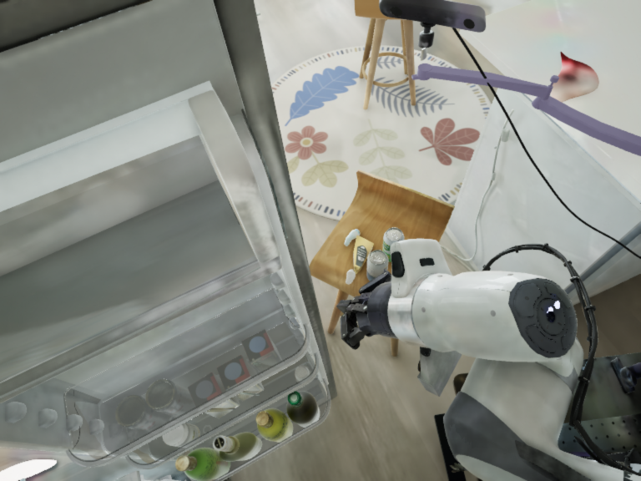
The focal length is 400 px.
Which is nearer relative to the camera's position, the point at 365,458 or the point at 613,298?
the point at 365,458

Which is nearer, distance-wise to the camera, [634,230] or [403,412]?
[634,230]

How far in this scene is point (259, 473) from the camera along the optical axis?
5.202 feet

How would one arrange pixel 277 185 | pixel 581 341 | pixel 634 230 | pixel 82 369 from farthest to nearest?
1. pixel 581 341
2. pixel 634 230
3. pixel 82 369
4. pixel 277 185

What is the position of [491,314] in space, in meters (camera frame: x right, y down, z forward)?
(0.150, 0.065, 0.355)

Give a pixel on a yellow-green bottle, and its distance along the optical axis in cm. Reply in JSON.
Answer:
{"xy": [281, 429], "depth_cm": 92.0}

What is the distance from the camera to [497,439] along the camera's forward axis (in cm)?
36.2

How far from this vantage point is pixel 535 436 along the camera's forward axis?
363mm

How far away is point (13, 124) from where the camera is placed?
0.837ft

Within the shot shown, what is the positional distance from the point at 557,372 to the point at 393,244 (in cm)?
21.1

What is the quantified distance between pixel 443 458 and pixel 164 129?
5.294ft

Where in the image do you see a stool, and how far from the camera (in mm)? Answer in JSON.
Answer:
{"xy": [375, 16], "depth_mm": 2045}

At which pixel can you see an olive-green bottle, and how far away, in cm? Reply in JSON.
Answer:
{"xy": [247, 446], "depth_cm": 92.8}

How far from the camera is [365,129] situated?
8.126ft

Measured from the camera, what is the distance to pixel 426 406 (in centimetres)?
166.2

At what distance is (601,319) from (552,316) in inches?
70.52

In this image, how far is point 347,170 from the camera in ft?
7.612

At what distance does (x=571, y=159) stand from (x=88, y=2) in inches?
51.16

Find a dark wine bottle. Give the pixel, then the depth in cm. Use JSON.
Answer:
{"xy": [302, 408], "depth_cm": 90.3}

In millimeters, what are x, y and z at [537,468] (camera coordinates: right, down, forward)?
(187, 197, 348)

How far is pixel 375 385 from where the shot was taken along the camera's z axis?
1720 millimetres
